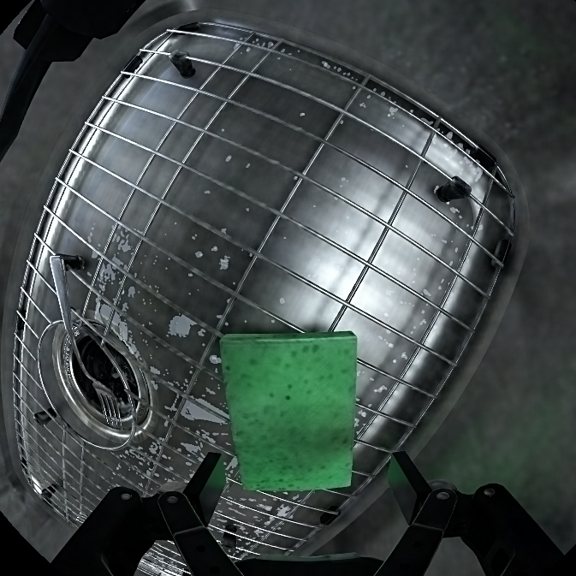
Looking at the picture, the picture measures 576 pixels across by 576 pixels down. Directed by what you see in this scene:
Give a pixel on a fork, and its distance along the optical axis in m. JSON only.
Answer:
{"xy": [61, 293], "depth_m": 0.151}

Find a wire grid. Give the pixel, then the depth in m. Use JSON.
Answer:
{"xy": [21, 322], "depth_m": 0.171}

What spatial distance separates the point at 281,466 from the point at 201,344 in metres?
0.104

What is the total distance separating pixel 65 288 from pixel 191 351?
0.111 m

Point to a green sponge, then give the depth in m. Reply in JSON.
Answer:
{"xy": [299, 415], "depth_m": 0.144}

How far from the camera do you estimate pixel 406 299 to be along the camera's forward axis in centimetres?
17.9

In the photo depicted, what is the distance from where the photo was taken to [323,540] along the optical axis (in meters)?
0.168

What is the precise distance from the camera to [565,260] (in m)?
0.102

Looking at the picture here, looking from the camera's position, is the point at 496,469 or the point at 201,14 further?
the point at 201,14

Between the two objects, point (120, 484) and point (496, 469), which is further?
point (120, 484)

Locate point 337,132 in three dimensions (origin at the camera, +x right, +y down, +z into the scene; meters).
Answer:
(0.035, -0.114, 0.168)

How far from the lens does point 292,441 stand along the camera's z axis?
146mm

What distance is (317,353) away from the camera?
14.1 centimetres

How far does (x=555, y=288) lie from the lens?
0.343 ft

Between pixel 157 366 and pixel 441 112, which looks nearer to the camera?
pixel 441 112

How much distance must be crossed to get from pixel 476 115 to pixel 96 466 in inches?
19.73

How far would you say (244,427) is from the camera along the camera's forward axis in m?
0.146

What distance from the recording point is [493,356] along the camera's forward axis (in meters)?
0.137

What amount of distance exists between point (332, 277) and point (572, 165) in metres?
0.194

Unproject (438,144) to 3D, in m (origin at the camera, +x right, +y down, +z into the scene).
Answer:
(0.116, -0.111, 0.161)
